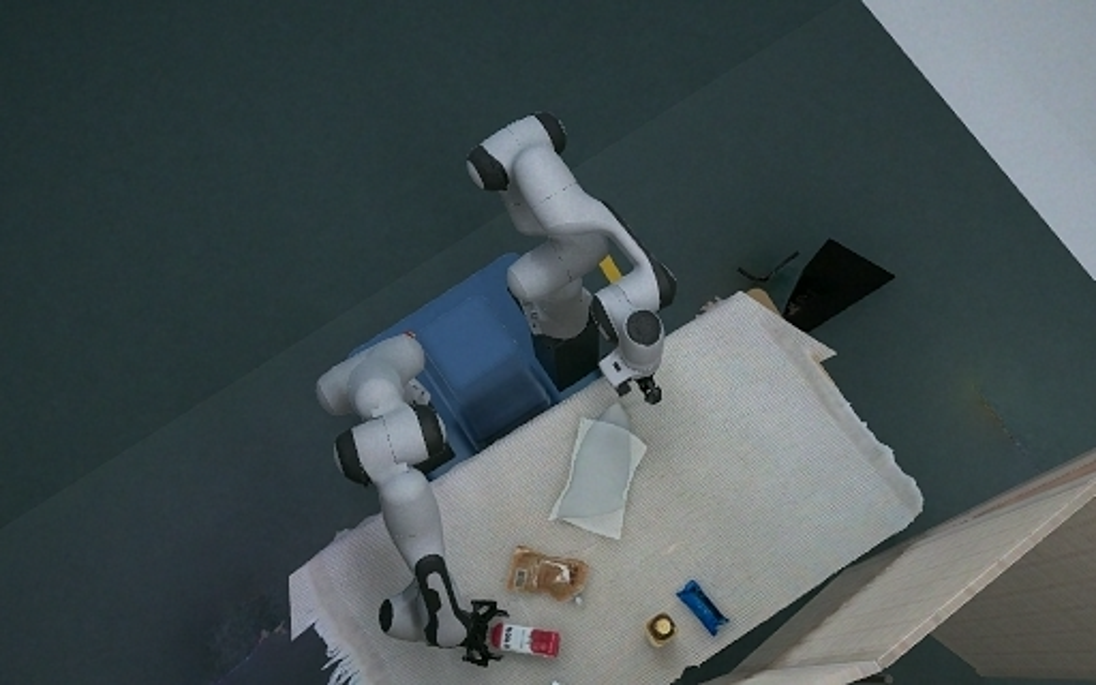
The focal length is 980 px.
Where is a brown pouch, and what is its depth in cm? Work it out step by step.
Position in the image: (555, 576)
Edge pixels: (511, 567), (584, 585)
Apparent size = √((584 − 511)² + (585 − 567)²) = 75 px
Actual size ≈ 17.8 cm
Depth = focal length × actual size / apparent size = 980 × 17.8 / 75 = 232.6 cm
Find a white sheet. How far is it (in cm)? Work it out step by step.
Position in the image: (602, 472)
Edge pixels: (584, 528), (614, 426)
Apparent size = √((614 − 584)² + (528 − 426)²) = 106 px
Actual size ≈ 26.3 cm
Depth = focal length × actual size / apparent size = 980 × 26.3 / 106 = 243.2 cm
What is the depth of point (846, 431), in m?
2.462
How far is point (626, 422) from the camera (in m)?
2.480
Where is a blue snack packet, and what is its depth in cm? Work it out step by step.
Position in the image: (701, 604)
Edge pixels: (685, 587), (718, 624)
Apparent size = √((718 − 685)² + (624 − 587)²) = 50 px
Actual size ≈ 11.4 cm
Depth = focal length × actual size / apparent size = 980 × 11.4 / 50 = 223.4 cm
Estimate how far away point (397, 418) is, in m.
1.901
